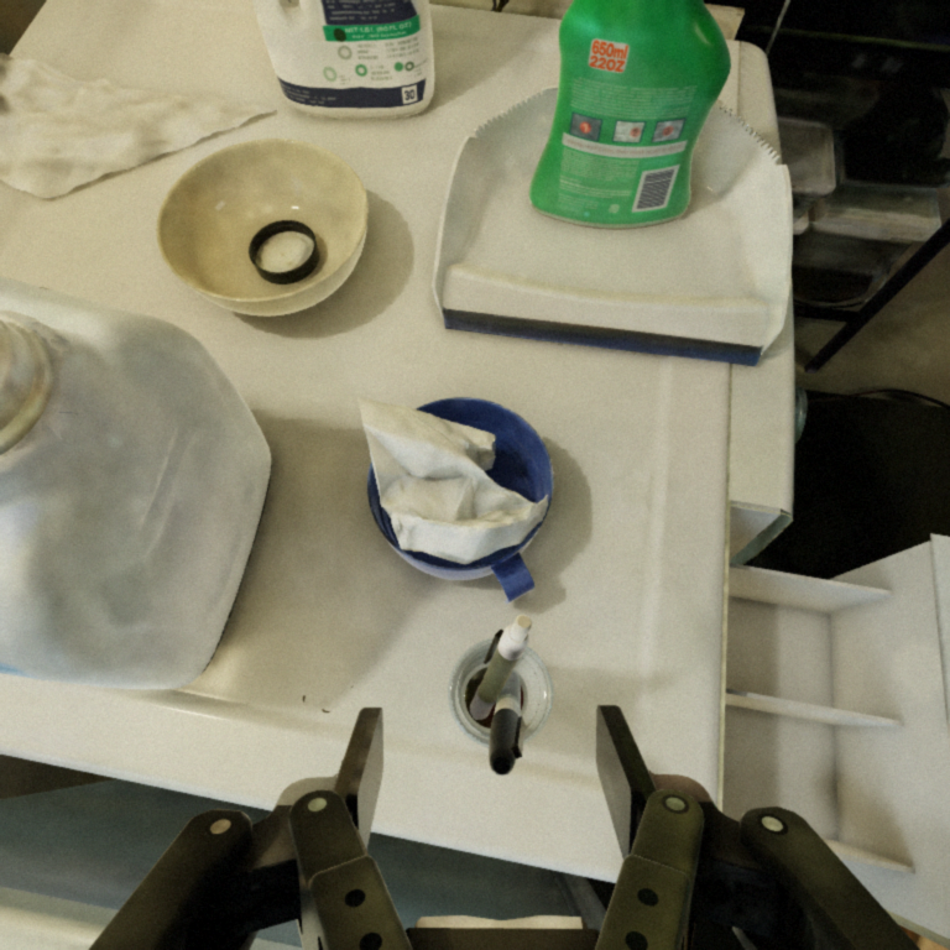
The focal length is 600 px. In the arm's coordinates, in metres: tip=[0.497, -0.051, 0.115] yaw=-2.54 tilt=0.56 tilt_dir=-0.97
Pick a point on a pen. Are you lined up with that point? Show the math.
Pen: at (505, 659)
Where the gripper would land: (482, 720)
Gap right in the picture ≈ 0.007 m
Gap up in the picture ≈ 0.023 m
Picture right, in the arm's axes = (cos(yaw), sin(yaw)) = (cos(-2.54), sin(-2.54)) = (-0.824, -0.566)
Picture up, in the arm's axes = (-sin(yaw), cos(yaw)) = (0.566, -0.824)
Move = gap right · picture right + gap up · picture up = 0.007 · (-0.824, -0.566) + 0.023 · (0.566, -0.824) = (0.007, -0.023) m
Goal = tip + move = (0.497, -0.051) + (0.007, -0.023) = (0.504, -0.074) m
Distance to move = √(0.007² + (-0.023)²) = 0.024 m
Lined up (within 0.02 m)? 0.024 ≥ 0.02, so no
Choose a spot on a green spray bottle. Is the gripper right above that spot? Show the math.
Green spray bottle: at (629, 150)
Where the gripper would land: (482, 720)
Gap right in the picture ≈ 0.098 m
Gap up in the picture ≈ 0.358 m
Picture right, in the arm's axes = (cos(yaw), sin(yaw)) = (cos(-2.54), sin(-2.54)) = (-0.824, -0.566)
Picture up, in the arm's axes = (-sin(yaw), cos(yaw)) = (0.566, -0.824)
Move = gap right · picture right + gap up · picture up = 0.098 · (-0.824, -0.566) + 0.358 · (0.566, -0.824) = (0.122, -0.350) m
Goal = tip + move = (0.497, -0.051) + (0.122, -0.350) = (0.619, -0.401) m
Distance to move = √(0.122² + (-0.350)²) = 0.371 m
Lined up (within 0.02 m)? 0.371 ≥ 0.02, so no
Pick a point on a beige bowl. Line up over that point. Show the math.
Beige bowl: at (248, 178)
Where the gripper would land: (482, 720)
Gap right in the picture ≈ -0.177 m
Gap up in the picture ≈ 0.377 m
Picture right, in the arm's axes = (cos(yaw), sin(yaw)) = (cos(-2.54), sin(-2.54)) = (-0.824, -0.566)
Picture up, in the arm's axes = (-sin(yaw), cos(yaw)) = (0.566, -0.824)
Move = gap right · picture right + gap up · picture up = -0.177 · (-0.824, -0.566) + 0.377 · (0.566, -0.824) = (0.359, -0.210) m
Goal = tip + move = (0.497, -0.051) + (0.359, -0.210) = (0.856, -0.261) m
Distance to move = √(0.359² + (-0.210)²) = 0.416 m
Already lined up (within 0.02 m)? 0.416 ≥ 0.02, so no
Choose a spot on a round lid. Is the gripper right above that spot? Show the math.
Round lid: at (292, 262)
Where the gripper would land: (482, 720)
Gap right in the picture ≈ -0.142 m
Gap up in the picture ≈ 0.316 m
Picture right, in the arm's axes = (cos(yaw), sin(yaw)) = (cos(-2.54), sin(-2.54)) = (-0.824, -0.566)
Picture up, in the arm's axes = (-sin(yaw), cos(yaw)) = (0.566, -0.824)
Move = gap right · picture right + gap up · picture up = -0.142 · (-0.824, -0.566) + 0.316 · (0.566, -0.824) = (0.296, -0.180) m
Goal = tip + move = (0.497, -0.051) + (0.296, -0.180) = (0.793, -0.231) m
Distance to move = √(0.296² + (-0.180)²) = 0.346 m
Lined up (within 0.02 m)? 0.346 ≥ 0.02, so no
